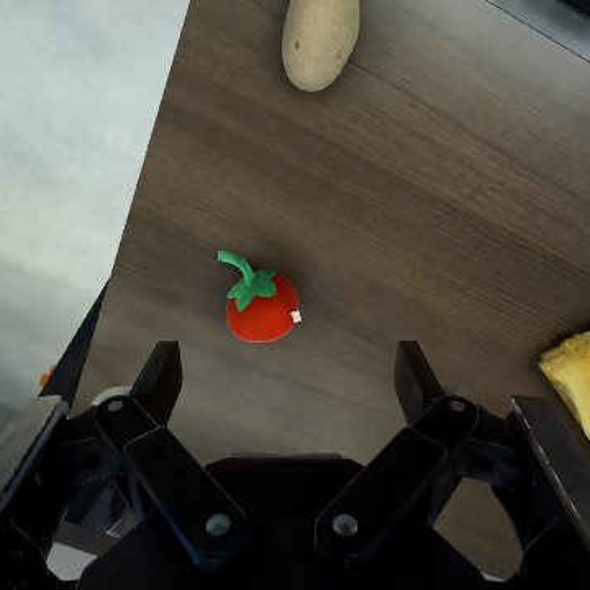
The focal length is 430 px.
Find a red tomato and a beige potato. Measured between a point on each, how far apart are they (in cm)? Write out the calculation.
Red tomato: pixel (277, 308), depth ≈ 29.0 cm
Beige potato: pixel (336, 28), depth ≈ 22.3 cm
Difference in the image plane ≈ 15.3 cm
Depth difference = 29.0 − 22.3 = 6.7 cm
Distance = √(difference in the image plane² + depth difference²) = √(15.3² + 6.7²) = 16.7 cm
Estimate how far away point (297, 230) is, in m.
0.312
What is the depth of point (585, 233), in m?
0.303
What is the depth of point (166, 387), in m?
0.153
